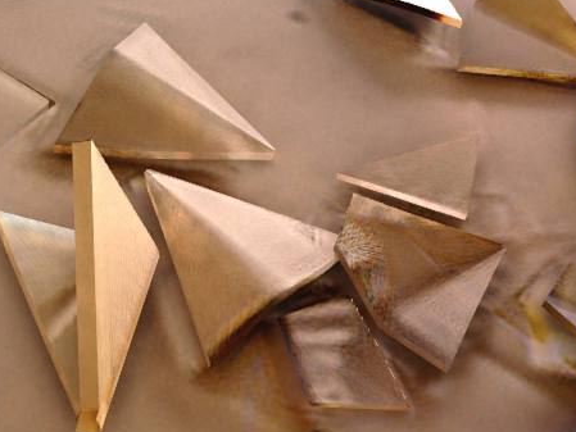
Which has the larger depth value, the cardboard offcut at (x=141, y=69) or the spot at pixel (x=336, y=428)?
The cardboard offcut at (x=141, y=69)

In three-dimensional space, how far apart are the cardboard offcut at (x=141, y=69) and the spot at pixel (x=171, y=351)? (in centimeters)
Around 8.7 centimeters

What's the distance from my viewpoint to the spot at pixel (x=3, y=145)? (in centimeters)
Around 35.3 centimeters

